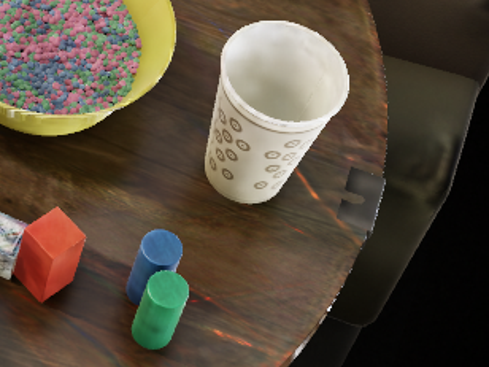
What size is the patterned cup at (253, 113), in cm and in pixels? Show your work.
Actual size ~ 13.5 cm
Endpoints: (207, 176), (315, 32)
Apparent size = sqrt((315 - 207)**2 + (176 - 32)**2) = 180 px
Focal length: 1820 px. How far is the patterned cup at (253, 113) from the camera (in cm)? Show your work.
Depth = focal length * actual size / apparent size = 1820 * 13.5 / 180 = 136.5 cm
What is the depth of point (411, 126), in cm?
201.6
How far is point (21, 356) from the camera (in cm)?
120.4
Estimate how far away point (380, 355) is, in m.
2.532
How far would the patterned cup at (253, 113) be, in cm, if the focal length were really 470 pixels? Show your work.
Depth = focal length * actual size / apparent size = 470 * 13.5 / 180 = 35.2 cm
